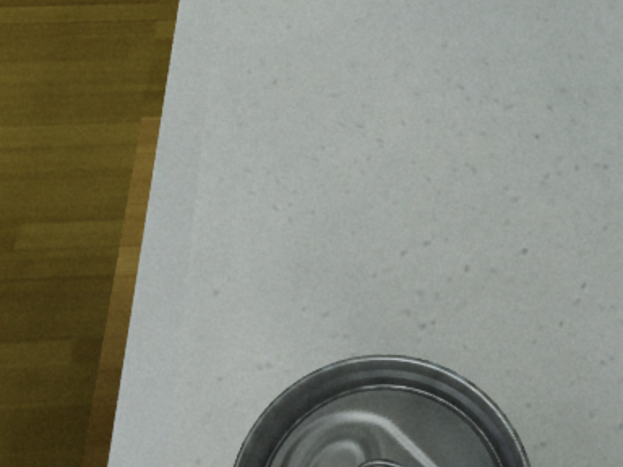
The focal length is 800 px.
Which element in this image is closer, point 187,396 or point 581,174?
point 187,396

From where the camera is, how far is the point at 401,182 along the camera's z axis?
1.120 ft

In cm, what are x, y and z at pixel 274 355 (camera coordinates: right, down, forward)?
(-1.3, 4.5, 29.9)

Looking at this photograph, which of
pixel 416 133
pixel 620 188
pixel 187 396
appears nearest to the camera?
pixel 187 396

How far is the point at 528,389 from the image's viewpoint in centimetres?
28.2

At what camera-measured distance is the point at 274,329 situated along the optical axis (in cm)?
30.5

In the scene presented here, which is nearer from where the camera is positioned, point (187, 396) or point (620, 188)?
point (187, 396)

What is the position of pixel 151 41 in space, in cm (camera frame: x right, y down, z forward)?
(-32.2, -39.2, 168.4)

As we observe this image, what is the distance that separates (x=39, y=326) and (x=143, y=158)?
0.360 meters

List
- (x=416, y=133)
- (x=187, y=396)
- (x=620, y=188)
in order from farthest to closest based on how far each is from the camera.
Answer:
1. (x=416, y=133)
2. (x=620, y=188)
3. (x=187, y=396)

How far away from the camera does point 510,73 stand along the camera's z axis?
375 millimetres

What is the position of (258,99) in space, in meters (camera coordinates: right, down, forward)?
(-0.024, -0.062, 0.376)

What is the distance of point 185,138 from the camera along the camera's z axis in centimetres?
36.5

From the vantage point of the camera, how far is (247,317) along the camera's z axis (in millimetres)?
310

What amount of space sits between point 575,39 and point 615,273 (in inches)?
5.38

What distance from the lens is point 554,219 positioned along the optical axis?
0.324 m

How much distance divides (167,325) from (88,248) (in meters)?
1.127

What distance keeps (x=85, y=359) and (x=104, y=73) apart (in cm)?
62.7

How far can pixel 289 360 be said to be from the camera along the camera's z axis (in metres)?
0.297

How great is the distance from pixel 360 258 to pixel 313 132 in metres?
0.071

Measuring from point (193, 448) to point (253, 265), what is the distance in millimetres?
76

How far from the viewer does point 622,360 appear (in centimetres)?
28.5
